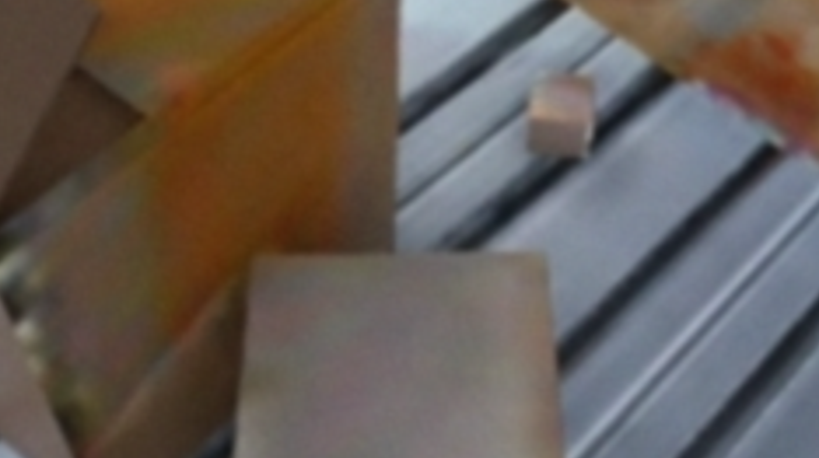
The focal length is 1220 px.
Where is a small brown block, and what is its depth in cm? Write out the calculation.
Location: (558, 110)
Endpoints: (556, 157), (565, 73)
Apparent span = sqrt((565 - 556)**2 + (157 - 73)**2) = 84 px
Actual span ~ 2.3 cm
Distance = focal length * actual span / apparent span = 1220 * 2.3 / 84 = 33.4 cm
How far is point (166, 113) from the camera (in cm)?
19.4
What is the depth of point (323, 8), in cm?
21.4
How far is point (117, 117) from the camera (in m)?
0.196
